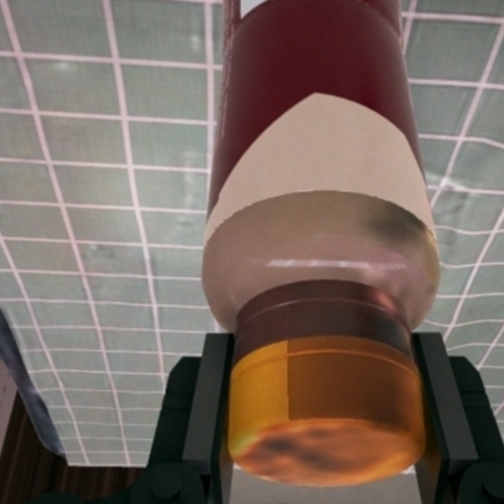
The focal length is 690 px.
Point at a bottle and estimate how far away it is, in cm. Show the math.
Location: (298, 55)
Edges: (210, 168), (424, 168)
Size in the image = 424 - 210 = 214 px
Actual size ~ 5.0 cm
Distance from the camera = focal length * actual size / size in the image = 690 * 5.0 / 214 = 16.1 cm
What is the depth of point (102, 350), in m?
0.592
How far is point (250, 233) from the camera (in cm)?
14.1
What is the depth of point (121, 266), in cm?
49.1
